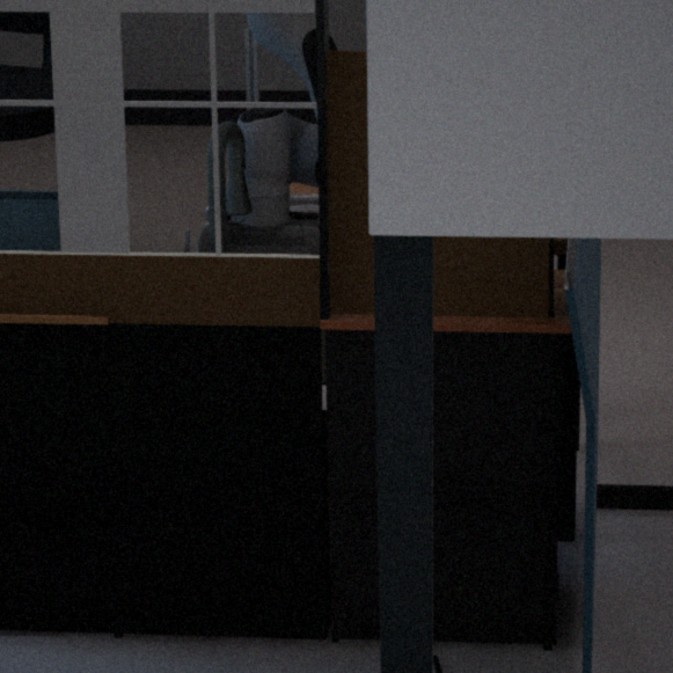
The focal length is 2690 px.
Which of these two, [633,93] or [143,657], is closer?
[633,93]

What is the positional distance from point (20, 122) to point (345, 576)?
1.772 m

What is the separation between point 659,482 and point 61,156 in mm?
1404

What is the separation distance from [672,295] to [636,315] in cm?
16.9

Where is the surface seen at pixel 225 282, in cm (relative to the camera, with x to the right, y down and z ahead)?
(-16.6, -8.1, 400.8)

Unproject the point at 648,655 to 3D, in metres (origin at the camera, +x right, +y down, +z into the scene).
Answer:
(0.478, 0.488, 4.121)

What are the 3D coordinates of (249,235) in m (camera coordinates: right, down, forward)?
(-0.136, -0.158, 4.204)

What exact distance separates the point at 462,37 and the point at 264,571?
1.515 m

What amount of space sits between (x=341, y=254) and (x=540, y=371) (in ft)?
1.129

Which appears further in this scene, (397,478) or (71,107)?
(71,107)

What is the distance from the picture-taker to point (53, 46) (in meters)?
3.922

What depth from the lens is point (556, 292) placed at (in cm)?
412.5

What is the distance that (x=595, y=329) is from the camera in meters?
3.889

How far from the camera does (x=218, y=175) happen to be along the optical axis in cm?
395.7

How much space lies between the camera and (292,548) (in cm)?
413.0

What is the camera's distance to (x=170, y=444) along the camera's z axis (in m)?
4.098

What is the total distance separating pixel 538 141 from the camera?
111.76 inches

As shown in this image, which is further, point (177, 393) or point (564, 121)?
point (177, 393)

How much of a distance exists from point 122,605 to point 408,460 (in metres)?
1.309

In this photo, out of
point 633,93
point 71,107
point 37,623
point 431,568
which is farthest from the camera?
point 37,623

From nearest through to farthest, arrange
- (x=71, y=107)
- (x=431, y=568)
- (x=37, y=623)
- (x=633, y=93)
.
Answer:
(x=633, y=93), (x=431, y=568), (x=71, y=107), (x=37, y=623)

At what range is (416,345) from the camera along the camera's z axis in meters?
2.937

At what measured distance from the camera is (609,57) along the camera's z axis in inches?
110.38
